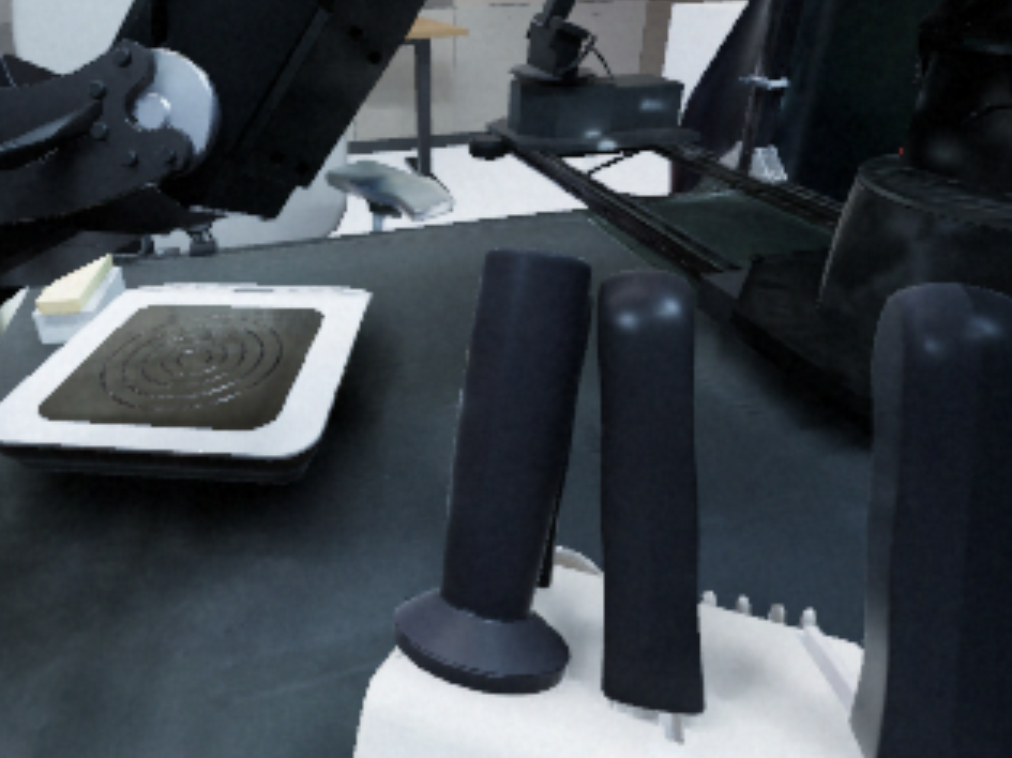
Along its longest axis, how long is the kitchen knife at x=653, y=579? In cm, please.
About 5.3 centimeters.
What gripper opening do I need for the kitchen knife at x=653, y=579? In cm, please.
About 1.1 centimeters.
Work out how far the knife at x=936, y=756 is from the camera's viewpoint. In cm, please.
About 6.7 centimeters.
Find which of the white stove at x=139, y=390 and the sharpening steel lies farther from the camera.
The white stove.
